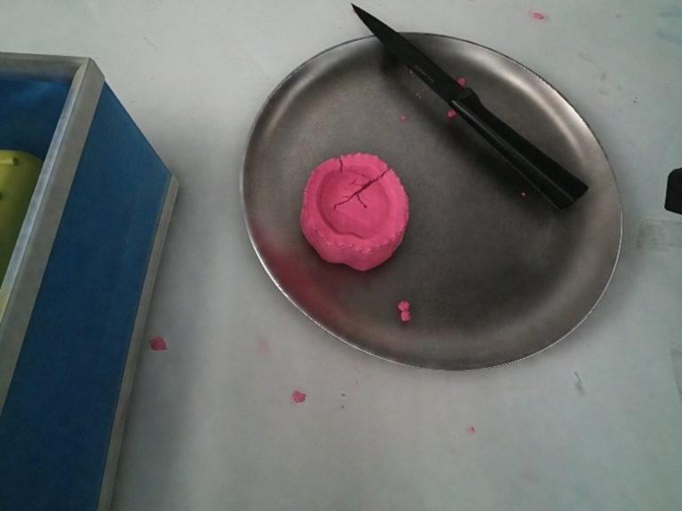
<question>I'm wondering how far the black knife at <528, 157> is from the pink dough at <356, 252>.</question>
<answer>Around 14.2 cm.</answer>
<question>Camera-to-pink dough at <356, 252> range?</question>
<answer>Around 19.9 cm.</answer>
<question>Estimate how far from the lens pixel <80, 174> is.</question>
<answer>Around 14.4 cm.</answer>
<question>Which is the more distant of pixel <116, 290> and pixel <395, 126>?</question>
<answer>Pixel <395, 126>.</answer>
